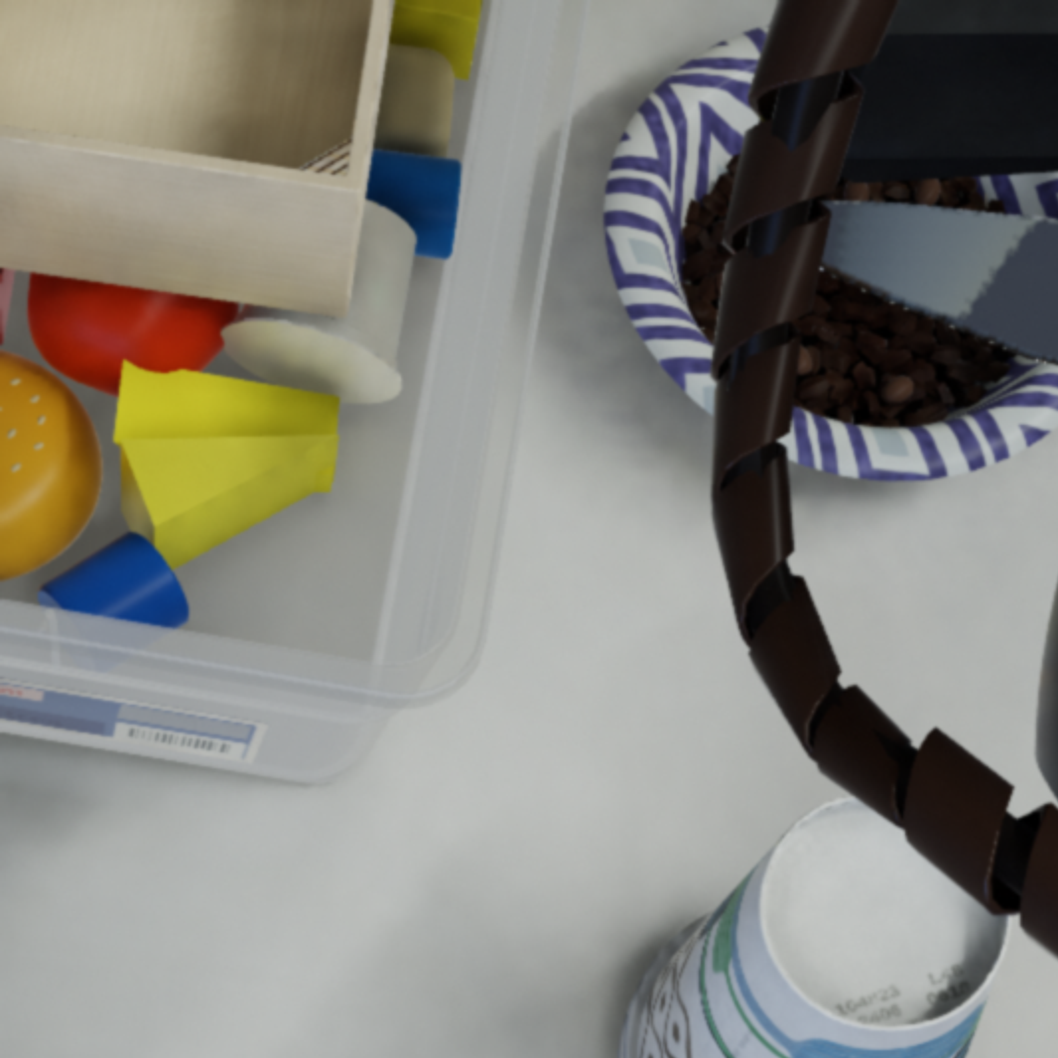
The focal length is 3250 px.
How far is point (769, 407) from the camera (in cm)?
40.0
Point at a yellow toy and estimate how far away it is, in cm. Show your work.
Position in the image: (201, 487)
Opposite edges: (121, 504), (297, 500)
Size in the image = sqrt((297 - 121)^2 + (504 - 500)^2) = 176 px
Real size ≈ 4.8 cm
Depth = focal length * real size / size in the image = 3250 * 4.8 / 176 = 88.6 cm
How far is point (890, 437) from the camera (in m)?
0.89
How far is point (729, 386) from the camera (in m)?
0.40
